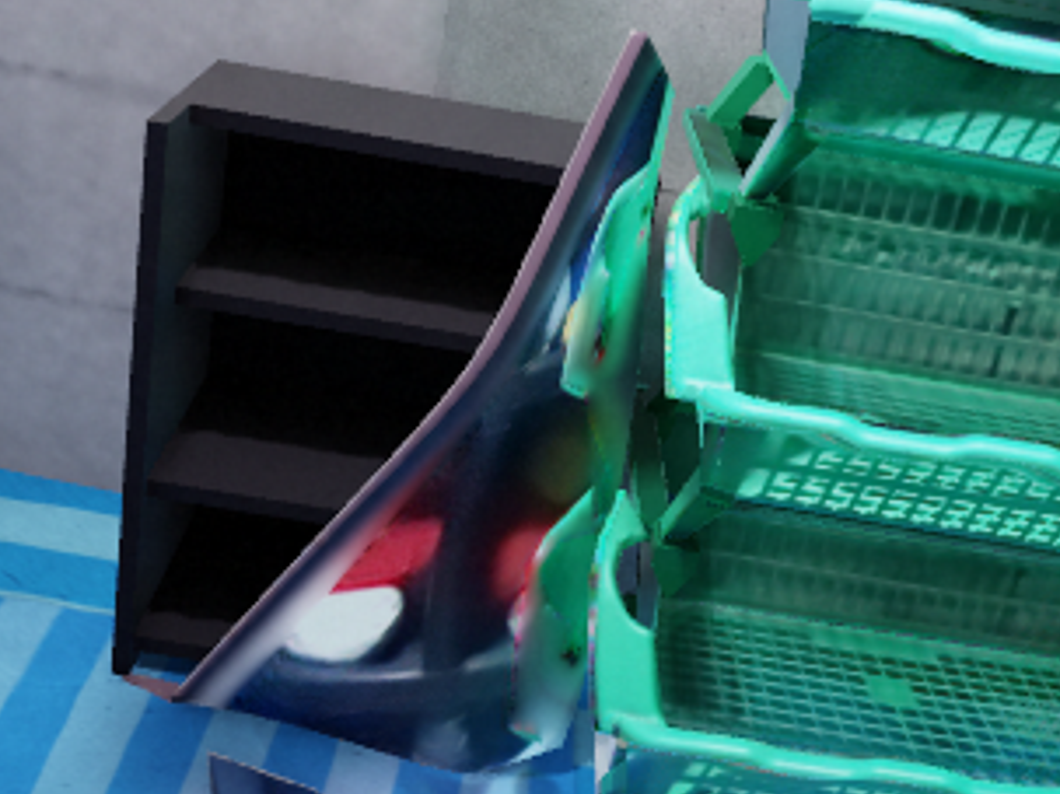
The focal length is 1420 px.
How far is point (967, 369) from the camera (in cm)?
117.6
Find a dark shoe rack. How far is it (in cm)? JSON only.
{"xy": [365, 442], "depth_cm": 115.5}
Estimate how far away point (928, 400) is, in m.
1.13
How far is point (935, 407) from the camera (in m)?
1.12
